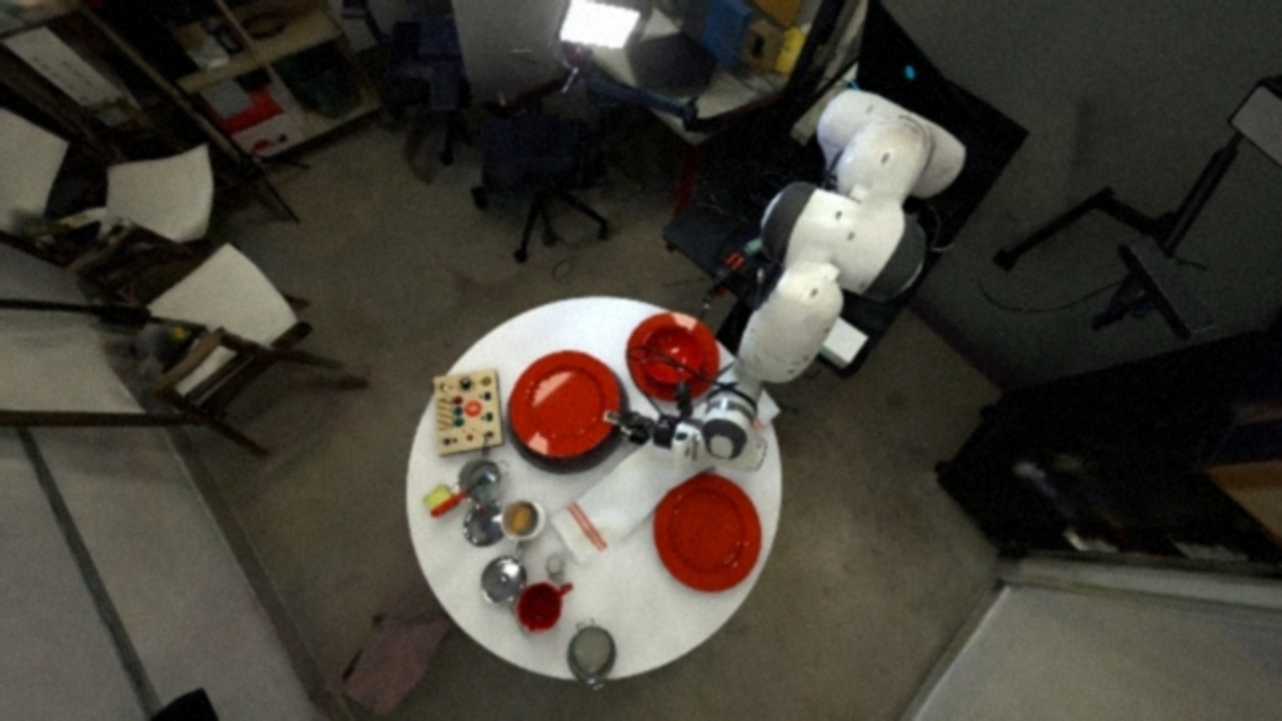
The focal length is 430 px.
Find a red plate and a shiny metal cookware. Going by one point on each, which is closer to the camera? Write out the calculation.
Red plate: at (579, 397), depth: about 102.7 cm
Shiny metal cookware: at (503, 581), depth: about 91.4 cm
Depths: 91.4 < 102.7
Closer: shiny metal cookware
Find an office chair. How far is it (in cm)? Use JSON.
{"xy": [519, 145], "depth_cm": 178.9}
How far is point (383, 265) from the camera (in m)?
2.01
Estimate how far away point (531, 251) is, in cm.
211.0
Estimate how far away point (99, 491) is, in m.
1.23
